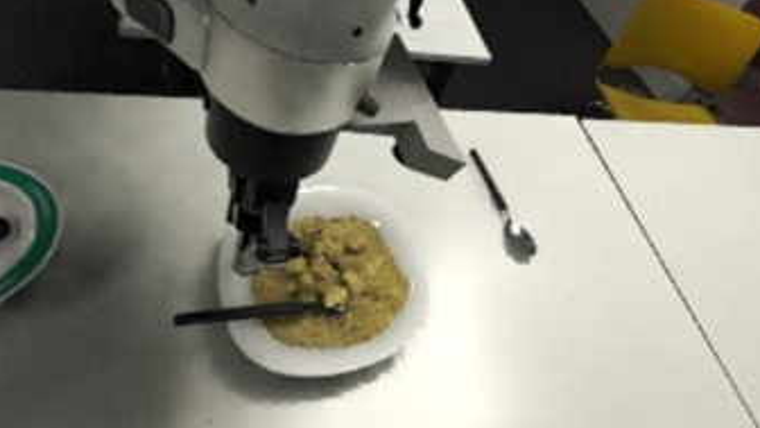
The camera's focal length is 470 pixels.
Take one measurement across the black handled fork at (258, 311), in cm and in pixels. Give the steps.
Real size ≈ 16.8 cm
Edges: (174, 317), (350, 306)
Size in pixels = √((350 − 174)² + (317 − 306)²) = 176 px
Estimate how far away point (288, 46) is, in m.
0.195
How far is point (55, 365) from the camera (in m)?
0.404
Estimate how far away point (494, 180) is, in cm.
71.1
